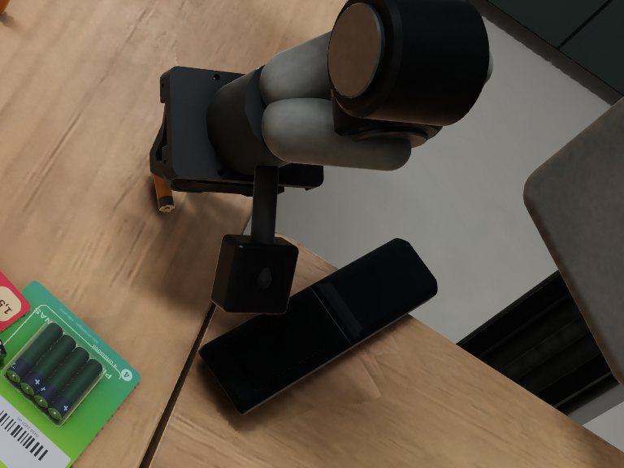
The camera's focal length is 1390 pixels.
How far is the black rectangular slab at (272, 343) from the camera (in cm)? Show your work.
Physical size ≈ 3.2 cm
Endpoints: (261, 325), (288, 369)
Size in pixels = √((288 - 261)² + (369 - 325)²) = 52 px
Depth = focal length × physical size / size in pixels = 1390 × 3.2 / 52 = 85.5 cm
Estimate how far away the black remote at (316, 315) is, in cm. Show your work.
Physical size ≈ 4.9 cm
Endpoints: (301, 290), (340, 354)
Size in pixels = √((340 - 301)² + (354 - 290)²) = 75 px
Depth = focal length × physical size / size in pixels = 1390 × 4.9 / 75 = 90.8 cm
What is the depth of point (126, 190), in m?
0.899
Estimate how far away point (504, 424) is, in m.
0.949
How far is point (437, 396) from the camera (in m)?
0.934
